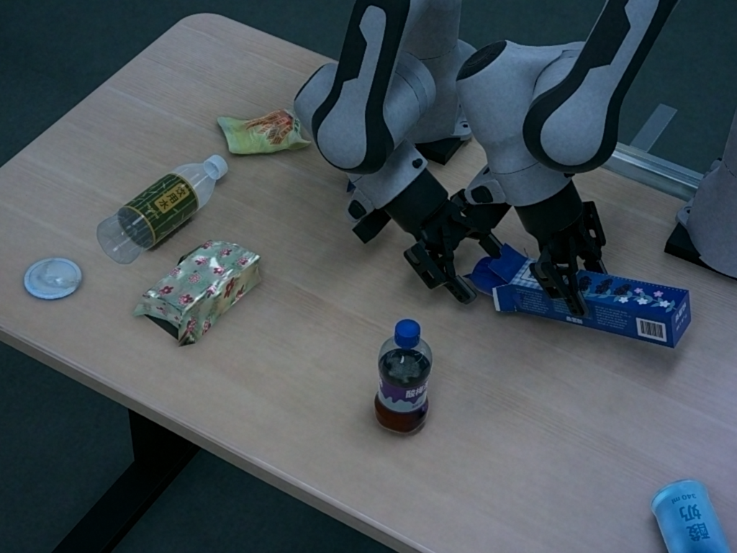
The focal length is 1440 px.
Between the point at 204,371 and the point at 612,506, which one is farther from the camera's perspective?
the point at 204,371

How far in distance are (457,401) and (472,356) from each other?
0.08 meters

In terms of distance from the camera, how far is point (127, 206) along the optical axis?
1847 millimetres

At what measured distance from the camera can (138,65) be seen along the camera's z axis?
7.083ft

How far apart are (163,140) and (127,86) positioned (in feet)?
0.45

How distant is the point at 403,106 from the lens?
167.4 centimetres

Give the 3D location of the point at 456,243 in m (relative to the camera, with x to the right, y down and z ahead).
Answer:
(0.111, -0.042, 1.814)

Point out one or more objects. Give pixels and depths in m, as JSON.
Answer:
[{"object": "green snack bag", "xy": [239, 137], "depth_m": 2.026}, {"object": "clear water bottle", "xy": [128, 225], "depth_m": 1.823}, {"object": "shiny floral snack pack", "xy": [212, 294], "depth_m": 1.785}, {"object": "dark drink bottle", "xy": [409, 371], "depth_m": 1.596}, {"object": "light blue bottle", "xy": [682, 528], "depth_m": 1.532}, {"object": "long open blue box", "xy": [607, 293], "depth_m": 1.723}]

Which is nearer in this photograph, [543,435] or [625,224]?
[543,435]

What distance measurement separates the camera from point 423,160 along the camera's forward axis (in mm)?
1794

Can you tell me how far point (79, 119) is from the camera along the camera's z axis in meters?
2.06

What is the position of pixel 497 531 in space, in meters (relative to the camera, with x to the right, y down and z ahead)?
(0.143, 0.282, 1.590)

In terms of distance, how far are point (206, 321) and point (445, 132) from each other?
0.47 m

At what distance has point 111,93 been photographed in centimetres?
210.9

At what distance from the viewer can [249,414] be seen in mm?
1693

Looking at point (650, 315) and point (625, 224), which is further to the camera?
point (625, 224)

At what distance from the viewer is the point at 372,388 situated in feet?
5.67

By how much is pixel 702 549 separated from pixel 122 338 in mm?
736
